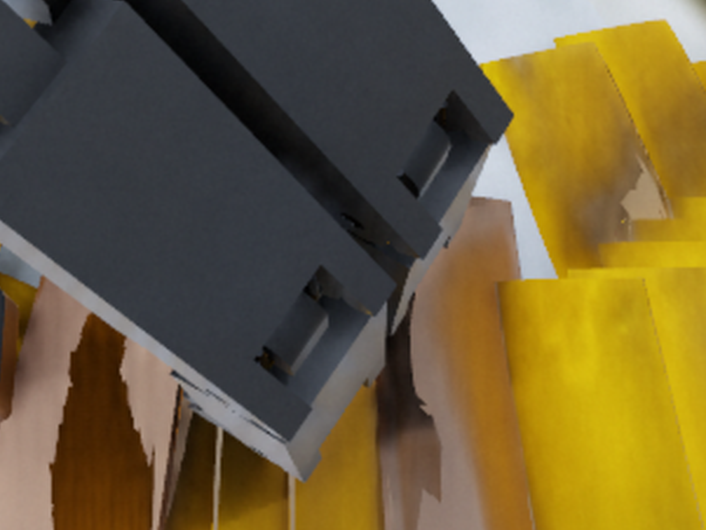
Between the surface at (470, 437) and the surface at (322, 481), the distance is 1 inch.
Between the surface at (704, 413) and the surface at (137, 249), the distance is 6 inches.
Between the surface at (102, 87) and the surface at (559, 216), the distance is 7 inches.
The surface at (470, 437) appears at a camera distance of 9 inches.
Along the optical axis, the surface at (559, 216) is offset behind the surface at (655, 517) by 2 inches.
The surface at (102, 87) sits 5 inches from the camera.
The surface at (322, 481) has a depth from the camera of 9 inches.
